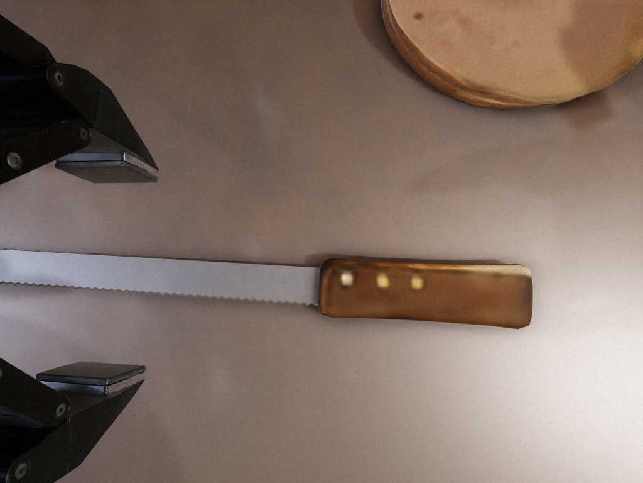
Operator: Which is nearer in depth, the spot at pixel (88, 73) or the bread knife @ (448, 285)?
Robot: The spot at pixel (88, 73)
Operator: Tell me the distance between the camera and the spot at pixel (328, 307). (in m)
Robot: ~0.239 m
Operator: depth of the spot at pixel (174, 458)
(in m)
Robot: ~0.248 m
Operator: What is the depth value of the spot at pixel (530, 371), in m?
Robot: ~0.248 m
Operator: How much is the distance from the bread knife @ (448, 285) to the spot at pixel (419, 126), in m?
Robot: ~0.103 m
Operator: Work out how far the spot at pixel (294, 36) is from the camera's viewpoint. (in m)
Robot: ~0.272 m
